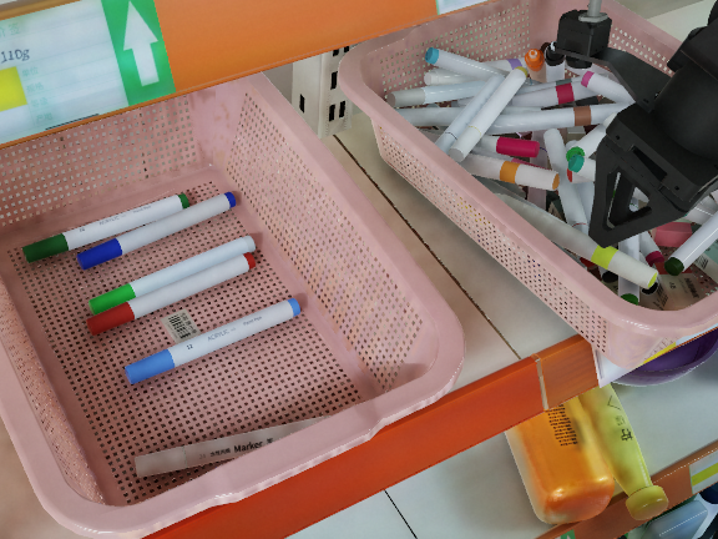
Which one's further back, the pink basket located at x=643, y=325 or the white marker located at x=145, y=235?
the white marker
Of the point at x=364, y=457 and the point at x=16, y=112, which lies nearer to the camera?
the point at x=16, y=112
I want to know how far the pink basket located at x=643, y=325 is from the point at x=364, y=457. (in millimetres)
192 mm
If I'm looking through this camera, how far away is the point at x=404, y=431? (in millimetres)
659 mm
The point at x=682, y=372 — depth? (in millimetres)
1123 mm
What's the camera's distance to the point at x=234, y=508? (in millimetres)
612 mm
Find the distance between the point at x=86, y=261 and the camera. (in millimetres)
728 mm
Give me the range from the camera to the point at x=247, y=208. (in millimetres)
788 mm
